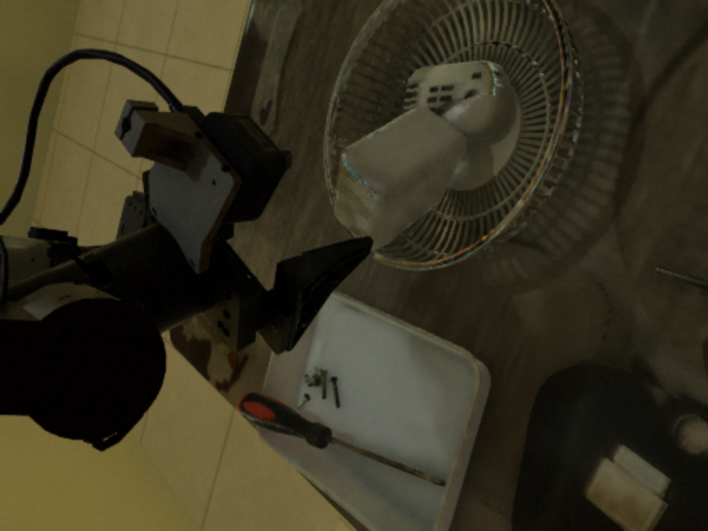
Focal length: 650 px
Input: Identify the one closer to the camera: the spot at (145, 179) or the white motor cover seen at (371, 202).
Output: spot at (145, 179)
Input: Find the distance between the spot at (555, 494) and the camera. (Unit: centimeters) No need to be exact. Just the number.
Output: 40
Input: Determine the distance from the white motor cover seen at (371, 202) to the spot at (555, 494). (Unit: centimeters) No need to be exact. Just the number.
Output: 22
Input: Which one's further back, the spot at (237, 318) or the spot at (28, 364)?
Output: spot at (237, 318)
